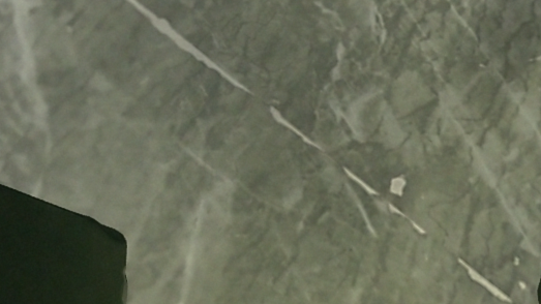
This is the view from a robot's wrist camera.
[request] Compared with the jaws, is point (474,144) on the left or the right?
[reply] Right
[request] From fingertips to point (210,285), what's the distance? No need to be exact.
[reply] 0.15 m
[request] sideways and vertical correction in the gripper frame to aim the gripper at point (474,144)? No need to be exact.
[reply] Right: 0.06 m and down: 0.05 m
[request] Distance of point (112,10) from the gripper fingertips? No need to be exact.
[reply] 0.21 m
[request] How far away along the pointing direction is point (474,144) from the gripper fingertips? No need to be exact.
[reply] 0.14 m
